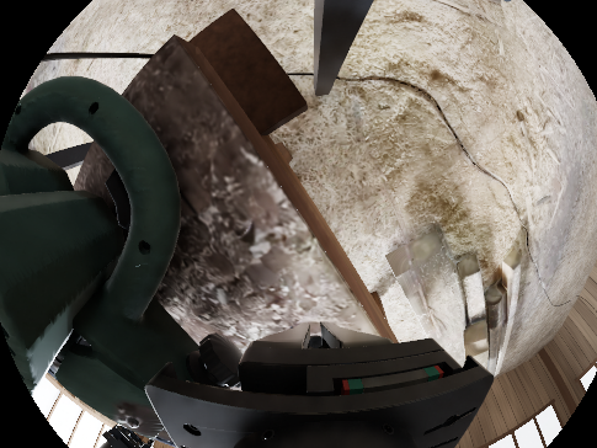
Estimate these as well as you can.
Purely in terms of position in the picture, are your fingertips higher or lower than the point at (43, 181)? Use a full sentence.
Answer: The fingertips are lower in the picture.
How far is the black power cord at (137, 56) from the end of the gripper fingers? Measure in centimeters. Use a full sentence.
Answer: The gap from the gripper tips to the black power cord at (137, 56) is around 41.6 cm.
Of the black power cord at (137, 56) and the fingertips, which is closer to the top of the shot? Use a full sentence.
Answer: The black power cord at (137, 56) is nearer the top of the shot than the fingertips.
